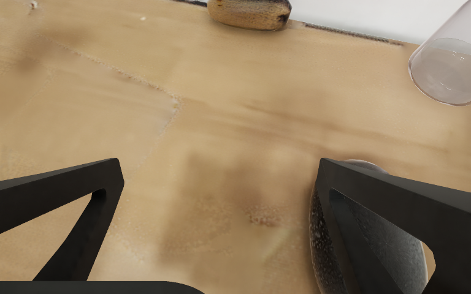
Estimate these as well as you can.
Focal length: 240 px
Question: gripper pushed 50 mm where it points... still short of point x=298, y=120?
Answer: Yep

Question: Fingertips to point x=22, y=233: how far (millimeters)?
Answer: Roughly 146 mm

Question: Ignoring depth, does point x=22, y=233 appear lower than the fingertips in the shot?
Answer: Yep

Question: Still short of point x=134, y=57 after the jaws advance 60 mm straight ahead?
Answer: Yep

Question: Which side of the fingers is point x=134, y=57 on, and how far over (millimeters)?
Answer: Left: 82 mm

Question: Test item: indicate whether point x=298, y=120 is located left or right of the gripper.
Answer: Right

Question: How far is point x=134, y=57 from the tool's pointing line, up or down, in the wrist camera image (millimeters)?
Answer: Up: 31 mm

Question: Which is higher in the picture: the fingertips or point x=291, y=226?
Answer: The fingertips

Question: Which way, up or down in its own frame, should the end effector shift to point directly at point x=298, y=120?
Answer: Down

